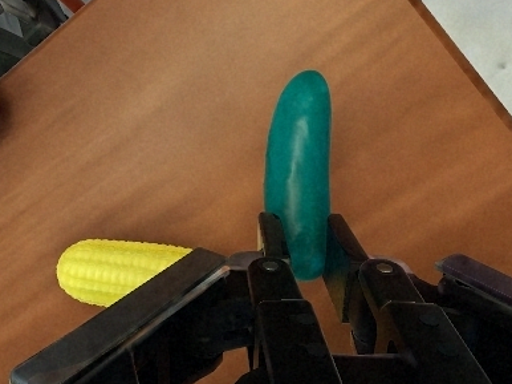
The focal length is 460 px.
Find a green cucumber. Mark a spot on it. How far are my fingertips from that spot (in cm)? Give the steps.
Where the fingertips would meet: pixel (298, 237), depth ≈ 16.9 cm
Green cucumber: pixel (296, 158), depth ≈ 15.9 cm
Forward = object depth - fingertip depth = 15.9 - 16.9 = -1.0 cm
Right of the fingertips ≈ -0.3 cm
Down from the fingertips ≈ -2.8 cm
Distance = sqrt(forward^2 + right^2 + down^2) = sqrt((-1.0)^2 + (-0.3)^2 + (-2.8)^2) = 3.0 cm
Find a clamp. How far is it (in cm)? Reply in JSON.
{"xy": [32, 13], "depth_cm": 32.1}
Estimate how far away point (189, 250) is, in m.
0.212
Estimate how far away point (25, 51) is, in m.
0.555
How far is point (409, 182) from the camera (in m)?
0.209
